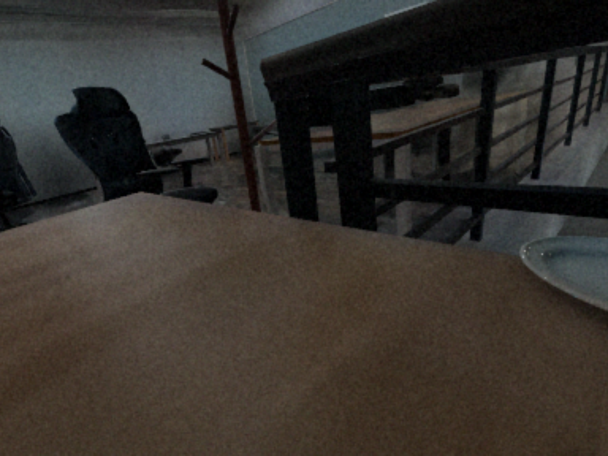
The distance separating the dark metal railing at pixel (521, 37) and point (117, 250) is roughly 590 millimetres.
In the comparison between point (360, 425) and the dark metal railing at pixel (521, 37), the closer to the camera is point (360, 425).
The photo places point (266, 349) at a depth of 251 millimetres.
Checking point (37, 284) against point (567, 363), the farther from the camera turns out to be point (37, 284).
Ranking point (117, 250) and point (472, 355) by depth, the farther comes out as point (117, 250).
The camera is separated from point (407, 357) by 233 millimetres.
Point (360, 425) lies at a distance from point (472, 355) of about 96 millimetres.
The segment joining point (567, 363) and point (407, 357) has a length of 93 millimetres.
